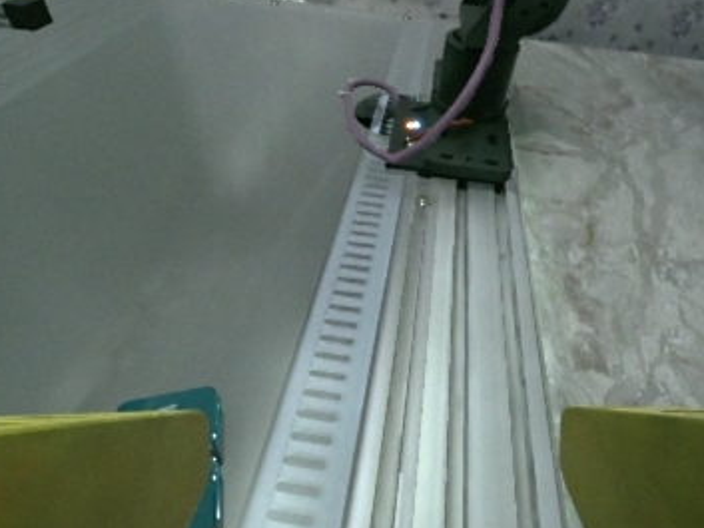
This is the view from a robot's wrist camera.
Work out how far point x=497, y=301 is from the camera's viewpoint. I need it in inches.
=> About 10.6 inches.
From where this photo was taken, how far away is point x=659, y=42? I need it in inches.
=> About 23.5 inches.
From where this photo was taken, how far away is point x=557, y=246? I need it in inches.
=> About 11.8 inches.
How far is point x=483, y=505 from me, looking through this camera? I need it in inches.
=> About 7.6 inches.
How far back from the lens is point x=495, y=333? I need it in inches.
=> About 9.9 inches.
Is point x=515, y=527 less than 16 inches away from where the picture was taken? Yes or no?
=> Yes.
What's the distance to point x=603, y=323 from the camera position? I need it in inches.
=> About 10.0 inches.
